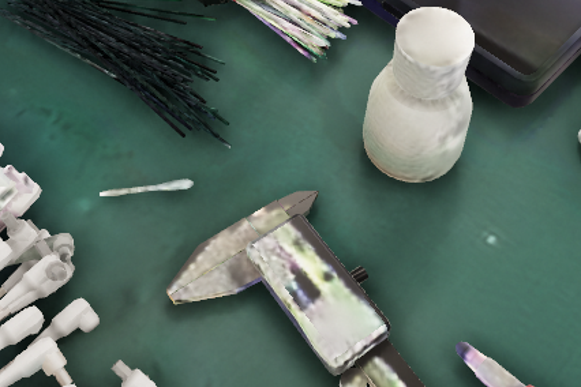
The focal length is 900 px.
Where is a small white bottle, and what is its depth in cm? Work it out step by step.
Position in the image: (416, 130)
Edge pixels: (365, 114), (466, 134)
Size in pixels = √((466 − 365)² + (134 − 114)²) = 103 px
Actual size ≈ 4.3 cm
Depth = focal length × actual size / size in pixels = 900 × 4.3 / 103 = 37.6 cm
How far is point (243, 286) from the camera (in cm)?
35.9
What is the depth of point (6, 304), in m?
0.345
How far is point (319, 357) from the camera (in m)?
0.344
